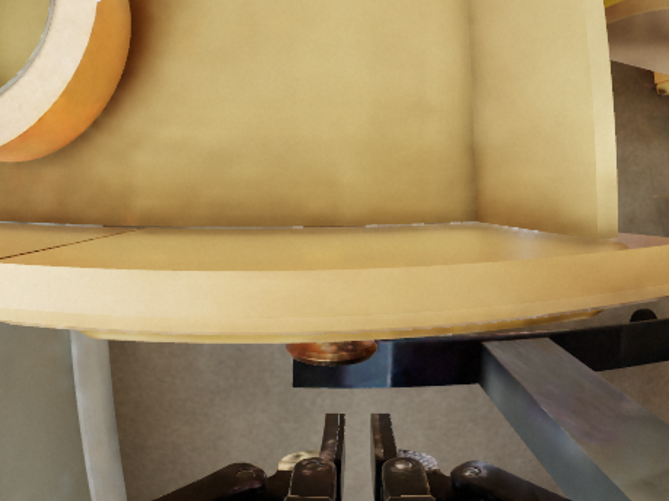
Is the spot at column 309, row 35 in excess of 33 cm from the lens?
No.
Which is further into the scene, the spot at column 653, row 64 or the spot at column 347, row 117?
The spot at column 653, row 64.
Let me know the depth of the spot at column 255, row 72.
23.6 cm.
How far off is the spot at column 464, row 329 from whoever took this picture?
14.4 cm.
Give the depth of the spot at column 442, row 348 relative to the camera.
72.7 cm.
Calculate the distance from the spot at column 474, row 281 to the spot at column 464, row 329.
2.5 cm.
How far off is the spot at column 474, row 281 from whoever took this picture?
12.3 cm.
